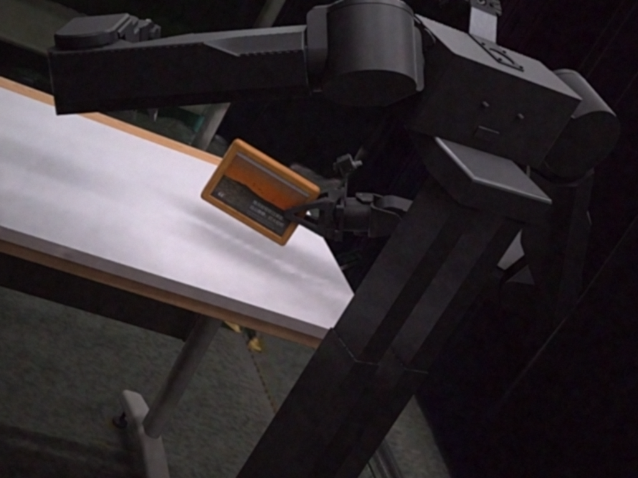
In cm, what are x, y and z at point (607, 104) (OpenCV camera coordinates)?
(76.3, -35.6, 389.9)

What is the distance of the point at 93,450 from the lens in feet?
10.358

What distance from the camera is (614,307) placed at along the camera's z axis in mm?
3569

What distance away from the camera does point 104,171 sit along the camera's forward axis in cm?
253.2

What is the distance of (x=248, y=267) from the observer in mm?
2502

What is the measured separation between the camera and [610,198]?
3.746m

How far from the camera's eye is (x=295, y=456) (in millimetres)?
2059

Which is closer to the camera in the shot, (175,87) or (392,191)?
(175,87)

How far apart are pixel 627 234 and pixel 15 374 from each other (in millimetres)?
1510

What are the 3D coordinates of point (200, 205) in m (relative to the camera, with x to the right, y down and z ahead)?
(-0.211, -0.059, 2.620)

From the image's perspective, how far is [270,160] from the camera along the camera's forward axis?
2.512 meters

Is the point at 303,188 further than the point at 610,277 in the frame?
No

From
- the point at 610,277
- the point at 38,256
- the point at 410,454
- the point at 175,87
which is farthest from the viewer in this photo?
the point at 410,454

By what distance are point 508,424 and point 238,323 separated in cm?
155.8

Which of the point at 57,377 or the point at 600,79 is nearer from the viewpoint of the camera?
the point at 57,377

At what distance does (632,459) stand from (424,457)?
70.0 cm

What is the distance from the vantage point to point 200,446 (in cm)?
339.1

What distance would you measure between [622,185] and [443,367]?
0.769m

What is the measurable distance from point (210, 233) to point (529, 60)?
28.06 inches

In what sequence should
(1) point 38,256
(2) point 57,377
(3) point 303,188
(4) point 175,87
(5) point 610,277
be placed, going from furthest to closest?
(5) point 610,277
(2) point 57,377
(3) point 303,188
(1) point 38,256
(4) point 175,87

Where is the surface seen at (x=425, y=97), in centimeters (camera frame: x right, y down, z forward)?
(13.7, -18.2, 189.7)

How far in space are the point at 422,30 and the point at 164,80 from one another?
0.340 m

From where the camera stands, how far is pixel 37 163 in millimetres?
2420
